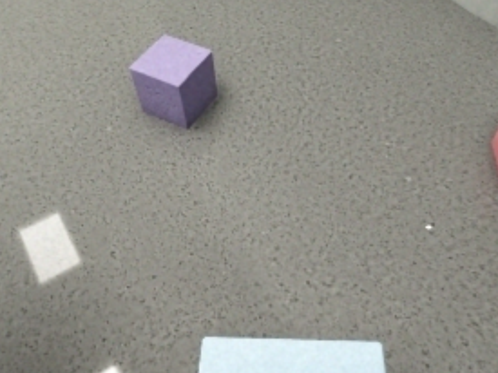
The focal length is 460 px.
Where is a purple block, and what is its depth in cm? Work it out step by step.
Position in the image: (180, 91)
Endpoints: (132, 63), (215, 96)
Span in the image = sqrt((215 - 132)**2 + (96 - 63)**2) = 89 px
Actual span ~ 8.0 cm
Depth = focal length * actual span / span in the image = 460 * 8.0 / 89 = 41.3 cm
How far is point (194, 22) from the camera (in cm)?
51.8
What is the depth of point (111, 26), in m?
0.516
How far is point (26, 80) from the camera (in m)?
0.463
